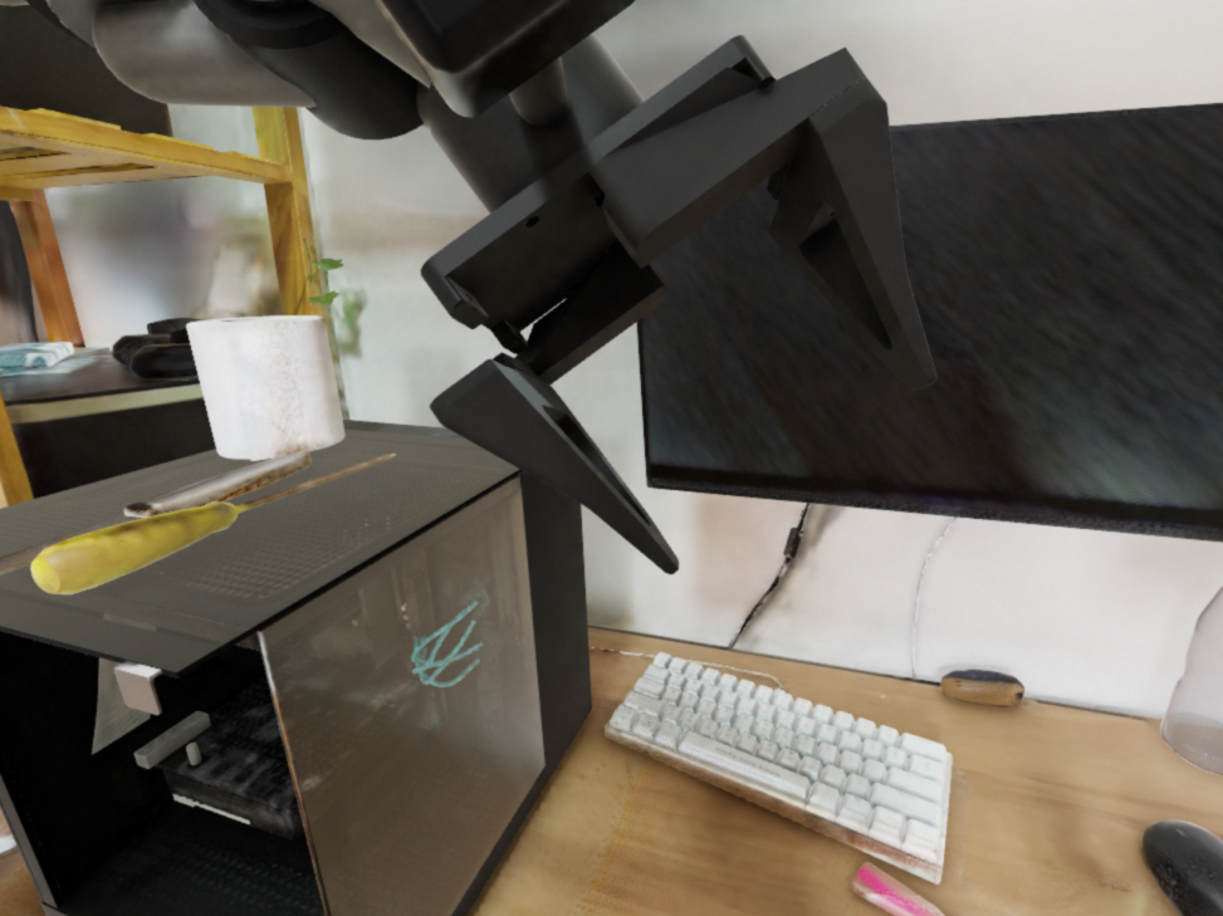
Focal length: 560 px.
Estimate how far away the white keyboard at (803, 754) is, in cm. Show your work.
Physical span ≈ 28.6 cm
Edge pixels: (638, 680), (947, 818)
Apparent span = √((947 - 638)² + (818 - 680)²) = 338 px
Distance = focal length · physical span / apparent span = 560 · 28.6 / 338 = 47.4 cm
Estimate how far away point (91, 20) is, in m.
0.16
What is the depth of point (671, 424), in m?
0.49
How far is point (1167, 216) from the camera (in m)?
0.34
